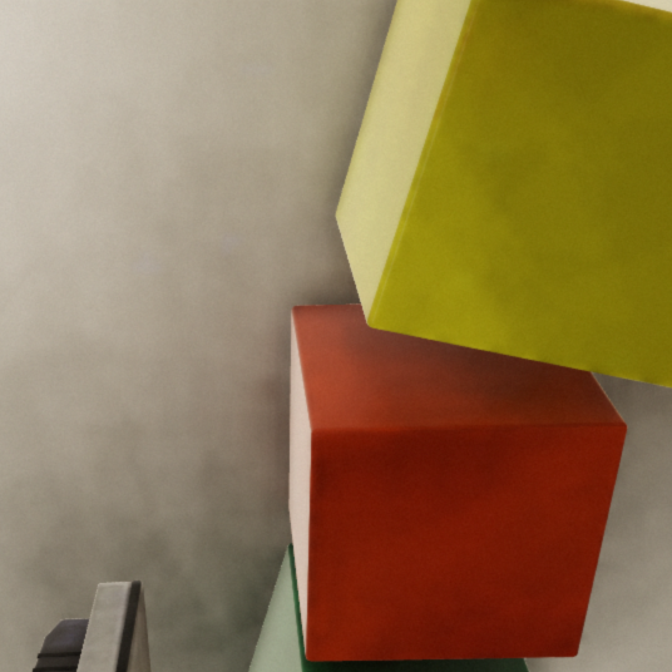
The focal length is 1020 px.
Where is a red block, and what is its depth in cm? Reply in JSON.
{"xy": [464, 540], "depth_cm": 17.0}
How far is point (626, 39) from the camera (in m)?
0.128
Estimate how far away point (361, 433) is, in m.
0.159
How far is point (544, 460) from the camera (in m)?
0.161
